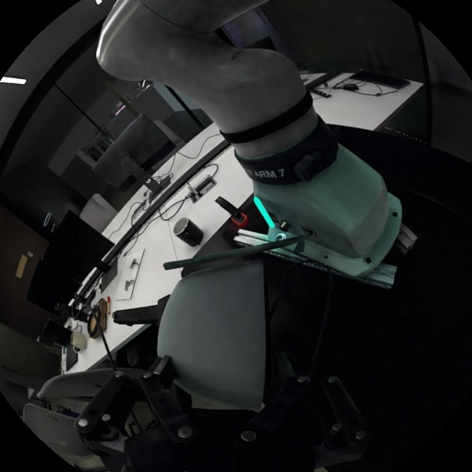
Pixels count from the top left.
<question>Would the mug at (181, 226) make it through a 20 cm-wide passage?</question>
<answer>Yes</answer>
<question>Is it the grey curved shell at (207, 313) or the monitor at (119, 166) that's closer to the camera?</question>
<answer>The grey curved shell</answer>
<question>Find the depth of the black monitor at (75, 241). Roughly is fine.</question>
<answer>86 cm</answer>
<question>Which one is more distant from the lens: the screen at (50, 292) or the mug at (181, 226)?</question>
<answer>The screen</answer>
